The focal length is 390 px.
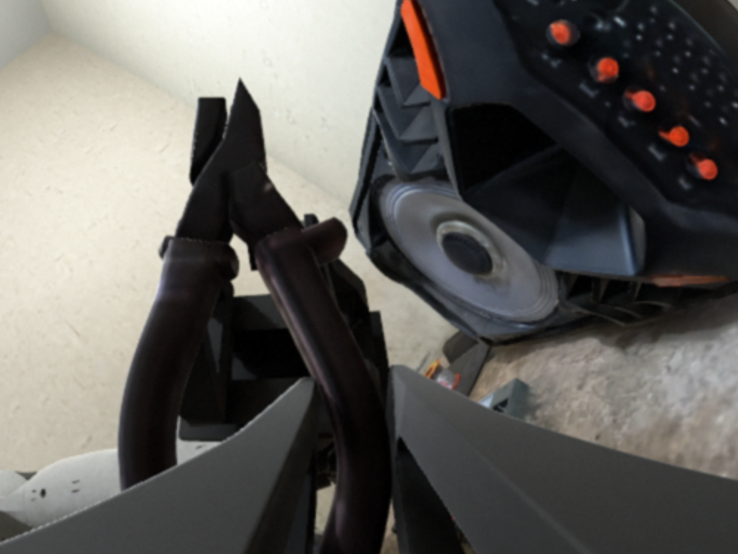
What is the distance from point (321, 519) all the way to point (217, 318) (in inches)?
25.96

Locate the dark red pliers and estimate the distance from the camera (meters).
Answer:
(235, 173), 0.084 meters

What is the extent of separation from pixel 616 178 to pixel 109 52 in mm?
1389

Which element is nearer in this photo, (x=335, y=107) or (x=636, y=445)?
(x=636, y=445)

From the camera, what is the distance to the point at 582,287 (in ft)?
0.839

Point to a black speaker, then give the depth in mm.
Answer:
(502, 84), 151 mm

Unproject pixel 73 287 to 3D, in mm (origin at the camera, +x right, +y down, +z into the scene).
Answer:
(-660, 31, 703)

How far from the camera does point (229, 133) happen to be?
0.285 ft

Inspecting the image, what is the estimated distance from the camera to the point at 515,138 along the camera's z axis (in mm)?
217

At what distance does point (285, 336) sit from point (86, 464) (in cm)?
26.8

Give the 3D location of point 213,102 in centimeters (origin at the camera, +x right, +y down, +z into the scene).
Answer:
(-4.0, -4.5, 8.9)

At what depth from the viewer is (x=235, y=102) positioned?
9.1cm

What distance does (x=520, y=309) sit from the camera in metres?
0.368

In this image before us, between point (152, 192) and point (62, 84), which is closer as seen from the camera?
point (152, 192)

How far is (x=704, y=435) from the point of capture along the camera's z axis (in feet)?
0.447

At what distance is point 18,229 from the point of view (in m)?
0.713

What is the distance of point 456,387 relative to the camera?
1.848 feet

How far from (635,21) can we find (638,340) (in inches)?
8.61

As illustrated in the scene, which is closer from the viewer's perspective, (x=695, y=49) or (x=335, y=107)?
(x=695, y=49)
